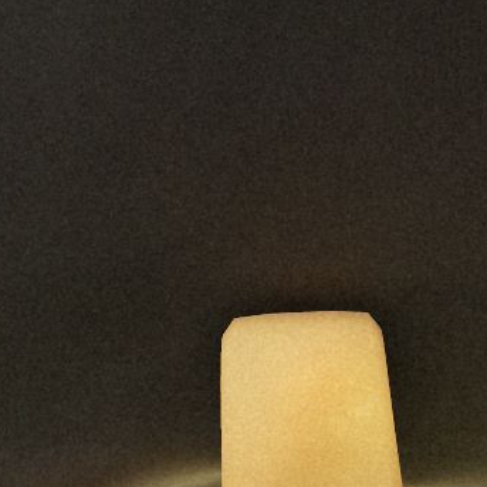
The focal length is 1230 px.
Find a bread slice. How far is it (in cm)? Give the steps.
Location: (330, 384)
Edges: (221, 449), (397, 446)
Apparent size = sqrt((397 - 221)**2 + (449 - 446)**2) = 176 px
True size ~ 1.7 cm
Depth = focal length * true size / apparent size = 1230 * 1.7 / 176 = 11.9 cm
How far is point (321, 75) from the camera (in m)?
0.108
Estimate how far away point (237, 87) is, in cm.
11.1
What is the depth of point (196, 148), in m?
0.118
